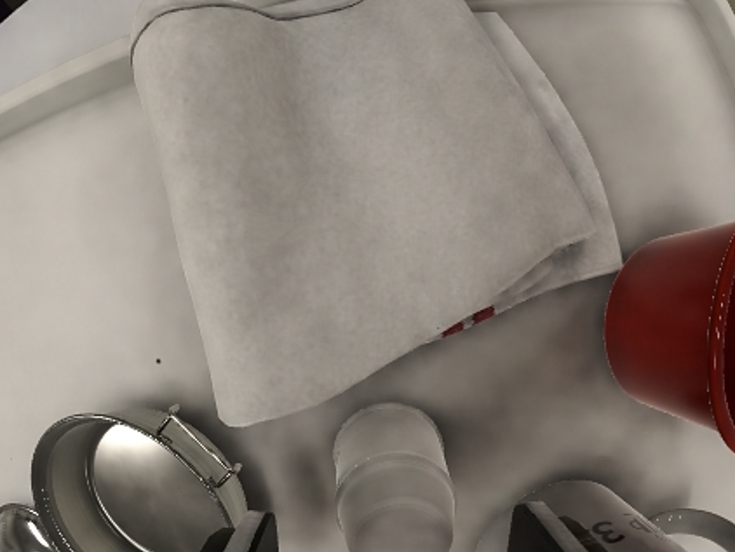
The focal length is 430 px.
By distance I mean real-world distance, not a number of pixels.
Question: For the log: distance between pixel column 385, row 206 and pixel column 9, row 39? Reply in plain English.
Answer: Measured in 3D, the distance from pixel column 385, row 206 to pixel column 9, row 39 is 280 millimeters.

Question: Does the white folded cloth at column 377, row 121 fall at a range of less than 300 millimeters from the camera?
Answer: yes

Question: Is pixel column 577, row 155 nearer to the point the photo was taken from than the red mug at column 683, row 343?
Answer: no

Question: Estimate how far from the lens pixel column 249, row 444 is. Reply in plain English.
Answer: Seen from the camera, pixel column 249, row 444 lies at a depth of 172 millimeters.

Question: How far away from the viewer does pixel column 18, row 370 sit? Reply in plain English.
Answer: The distance from the camera to pixel column 18, row 370 comes out to 172 millimeters.

